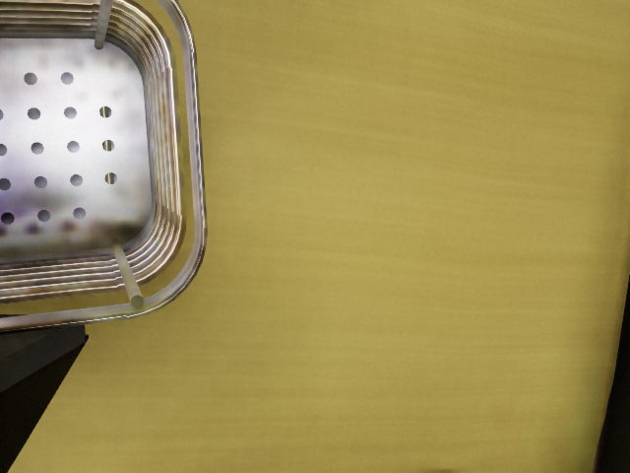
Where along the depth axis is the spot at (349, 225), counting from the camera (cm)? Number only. 31.0
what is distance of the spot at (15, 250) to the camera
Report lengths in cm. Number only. 22.4
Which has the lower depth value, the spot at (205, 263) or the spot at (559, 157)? spot at (205, 263)
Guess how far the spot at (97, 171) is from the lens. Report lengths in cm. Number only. 23.0
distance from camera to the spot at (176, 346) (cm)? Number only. 29.1
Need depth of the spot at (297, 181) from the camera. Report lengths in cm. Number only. 29.9
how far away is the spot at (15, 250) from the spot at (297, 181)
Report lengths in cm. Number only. 12.2
